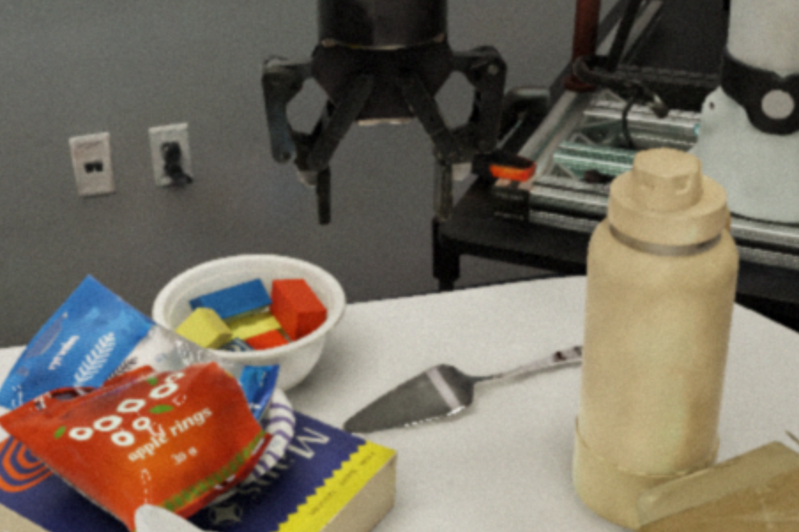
- From the red snack bag at (179, 458), how far is the tan water bottle at (642, 294) in inches?
= 11.7
- Camera-to-tan water bottle at (642, 294) range in inches?
= 28.4
- what is distance of the tan water bottle lid at (663, 216) to the camera
(in inches)
= 27.8
- Does the tan water bottle lid at (663, 216) surpass 4.3 inches in width?
= nope
- What's the distance to the long blue block at (237, 299) from the camera position in inches?
= 39.0
